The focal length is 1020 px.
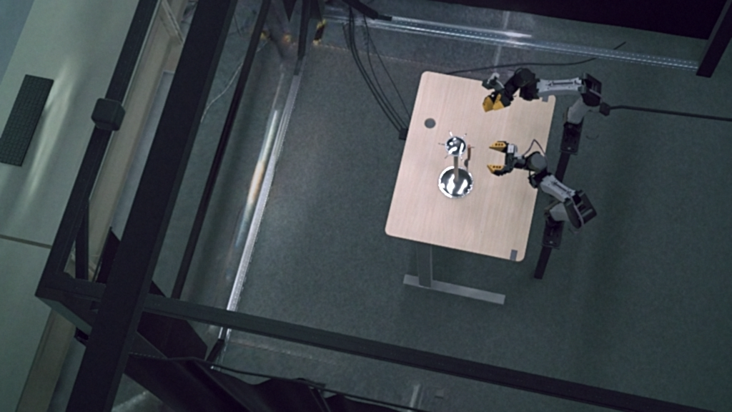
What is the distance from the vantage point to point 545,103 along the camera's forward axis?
4.525m

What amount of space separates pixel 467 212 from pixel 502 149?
1.239 feet

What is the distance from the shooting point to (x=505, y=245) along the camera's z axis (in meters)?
4.304

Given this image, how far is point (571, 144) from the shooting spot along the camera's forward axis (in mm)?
4430

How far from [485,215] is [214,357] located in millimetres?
1468

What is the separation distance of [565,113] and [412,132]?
67.3cm

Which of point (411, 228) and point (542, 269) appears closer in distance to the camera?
point (411, 228)

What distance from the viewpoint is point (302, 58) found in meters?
5.427

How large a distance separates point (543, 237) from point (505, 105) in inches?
24.34

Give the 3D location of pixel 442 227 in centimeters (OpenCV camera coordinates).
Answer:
(32.4, 9.0, 435.2)

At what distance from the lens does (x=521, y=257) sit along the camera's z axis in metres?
4.281

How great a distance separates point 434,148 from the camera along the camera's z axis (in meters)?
4.484

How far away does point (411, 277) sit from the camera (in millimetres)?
5020

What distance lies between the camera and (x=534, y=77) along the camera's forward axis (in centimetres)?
406.2

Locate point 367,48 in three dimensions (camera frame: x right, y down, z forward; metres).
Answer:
(0.010, -0.846, 5.508)

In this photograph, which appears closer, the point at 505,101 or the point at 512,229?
the point at 505,101

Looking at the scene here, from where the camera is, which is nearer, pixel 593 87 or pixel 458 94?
pixel 593 87
